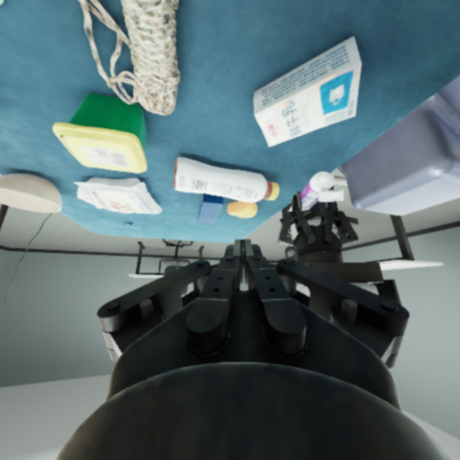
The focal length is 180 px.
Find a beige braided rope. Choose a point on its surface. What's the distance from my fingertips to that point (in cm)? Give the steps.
Where the fingertips would meet: at (243, 253), depth: about 15.3 cm
Beige braided rope: at (163, 70), depth: about 17.7 cm
Forward = object depth - fingertip depth = 17.7 - 15.3 = 2.4 cm
Right of the fingertips: about -7.7 cm
Down from the fingertips: about -17.8 cm
Straight-line distance = sqrt(forward^2 + right^2 + down^2) = sqrt(2.4^2 + (-7.7)^2 + (-17.8)^2) = 19.5 cm
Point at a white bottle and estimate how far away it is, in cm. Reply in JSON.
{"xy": [190, 174], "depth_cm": 31.9}
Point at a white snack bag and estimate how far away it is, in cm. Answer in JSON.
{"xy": [102, 192], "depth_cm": 40.7}
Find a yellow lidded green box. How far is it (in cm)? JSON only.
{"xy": [100, 104], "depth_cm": 22.2}
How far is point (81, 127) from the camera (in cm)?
20.0
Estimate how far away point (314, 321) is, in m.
0.066
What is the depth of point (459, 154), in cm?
35.2
